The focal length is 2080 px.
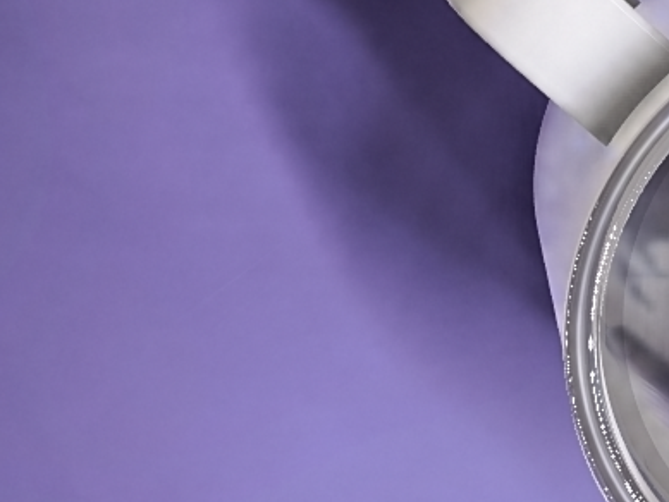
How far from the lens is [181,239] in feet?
1.20

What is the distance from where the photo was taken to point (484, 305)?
14.39 inches

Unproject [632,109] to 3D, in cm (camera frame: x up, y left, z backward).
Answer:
(1.9, -3.9, -27.0)

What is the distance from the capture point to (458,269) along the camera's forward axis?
0.36 metres

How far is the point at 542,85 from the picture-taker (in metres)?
0.27

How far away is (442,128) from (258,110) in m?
0.03

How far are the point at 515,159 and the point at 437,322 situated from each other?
0.106ft

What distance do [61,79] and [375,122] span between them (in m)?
0.06

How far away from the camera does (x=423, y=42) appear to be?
0.35m

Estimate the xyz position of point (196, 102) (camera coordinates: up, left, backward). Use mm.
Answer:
(26, 24, -360)

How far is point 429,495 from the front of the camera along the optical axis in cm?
37.4

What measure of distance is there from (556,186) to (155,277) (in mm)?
90

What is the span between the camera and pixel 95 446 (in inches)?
14.75

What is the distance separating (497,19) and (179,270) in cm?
11.3

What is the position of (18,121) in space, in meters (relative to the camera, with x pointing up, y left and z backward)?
(0.023, 0.055, -0.362)

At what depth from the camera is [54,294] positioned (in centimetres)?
36.8

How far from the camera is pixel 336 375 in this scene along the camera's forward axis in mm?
370
